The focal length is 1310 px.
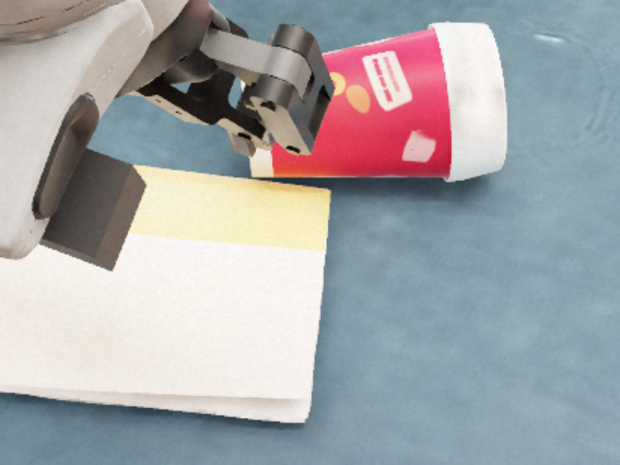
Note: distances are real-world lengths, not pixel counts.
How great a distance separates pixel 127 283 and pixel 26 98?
11.90 inches

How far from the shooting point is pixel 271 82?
15.13 inches

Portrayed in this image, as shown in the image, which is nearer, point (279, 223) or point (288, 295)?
point (288, 295)

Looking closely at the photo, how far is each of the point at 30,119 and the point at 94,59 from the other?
2.0cm

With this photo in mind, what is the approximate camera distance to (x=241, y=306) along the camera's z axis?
58.1cm

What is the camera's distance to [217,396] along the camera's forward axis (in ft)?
1.80

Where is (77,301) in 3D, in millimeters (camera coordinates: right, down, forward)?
(-104, 31, 580)

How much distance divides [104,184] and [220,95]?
0.363ft

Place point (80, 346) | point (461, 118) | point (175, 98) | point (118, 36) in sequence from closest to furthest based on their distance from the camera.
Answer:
point (118, 36) < point (175, 98) < point (80, 346) < point (461, 118)

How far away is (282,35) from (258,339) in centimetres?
20.6

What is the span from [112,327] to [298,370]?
3.39 inches

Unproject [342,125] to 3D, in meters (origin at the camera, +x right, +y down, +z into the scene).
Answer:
(0.015, -0.050, 0.618)

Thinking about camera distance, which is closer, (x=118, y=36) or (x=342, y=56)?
(x=118, y=36)

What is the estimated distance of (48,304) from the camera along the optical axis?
0.58 meters

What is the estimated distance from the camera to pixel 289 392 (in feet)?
1.76

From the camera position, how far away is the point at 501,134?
0.62 metres

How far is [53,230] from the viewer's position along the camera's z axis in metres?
0.32

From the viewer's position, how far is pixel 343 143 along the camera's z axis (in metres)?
0.62

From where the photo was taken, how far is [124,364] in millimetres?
552

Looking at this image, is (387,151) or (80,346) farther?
(387,151)

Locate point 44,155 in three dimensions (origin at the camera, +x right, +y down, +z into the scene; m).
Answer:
(-0.061, -0.017, 0.295)

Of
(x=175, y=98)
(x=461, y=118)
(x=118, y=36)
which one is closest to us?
(x=118, y=36)
